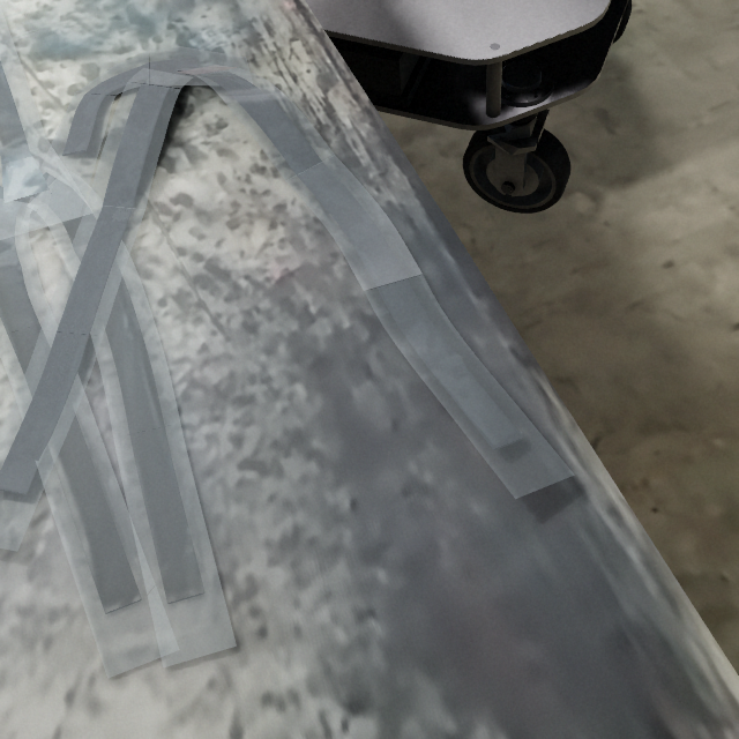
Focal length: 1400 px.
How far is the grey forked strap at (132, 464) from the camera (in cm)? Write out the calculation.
Physical span ≈ 10.4 cm
Endpoints: (45, 486), (186, 451)
Apparent span = √((186 - 45)² + (486 - 451)²) = 145 px
Distance from the camera = focal length · physical span / apparent span = 1400 · 10.4 / 145 = 100.4 cm
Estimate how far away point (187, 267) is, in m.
1.125
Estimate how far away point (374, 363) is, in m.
1.059
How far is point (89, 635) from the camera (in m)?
0.941
